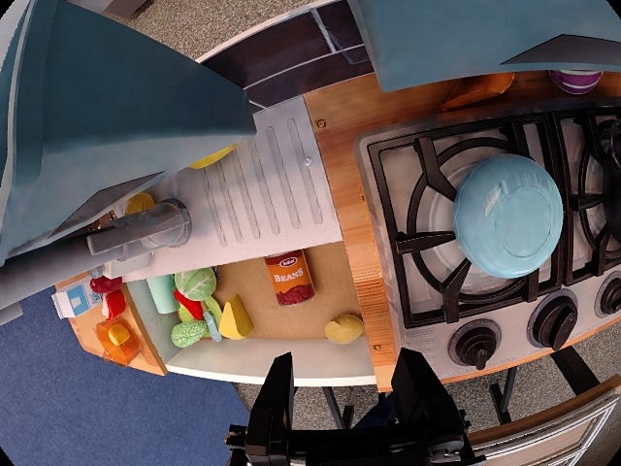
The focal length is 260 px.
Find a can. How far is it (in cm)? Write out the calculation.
Pixel: (284, 275)
Endpoints: (271, 283), (309, 272)
Size in pixels = sqrt((309 - 271)^2 + (283 - 272)^2) = 40 px
Real size ≈ 4.3 cm
Depth = focal length * real size / size in pixels = 260 * 4.3 / 40 = 27.9 cm
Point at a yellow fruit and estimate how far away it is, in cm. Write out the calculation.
Pixel: (345, 327)
Endpoints: (331, 340), (356, 316)
Size in pixels = sqrt((356 - 331)^2 + (340 - 316)^2) = 35 px
Real size ≈ 4.0 cm
Depth = focal length * real size / size in pixels = 260 * 4.0 / 35 = 29.7 cm
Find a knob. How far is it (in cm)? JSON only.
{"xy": [561, 308], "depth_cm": 13.1}
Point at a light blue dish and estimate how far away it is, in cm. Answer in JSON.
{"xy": [498, 201], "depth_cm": 10.6}
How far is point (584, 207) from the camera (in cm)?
10.7
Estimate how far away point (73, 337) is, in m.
0.447
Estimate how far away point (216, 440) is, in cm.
78.6
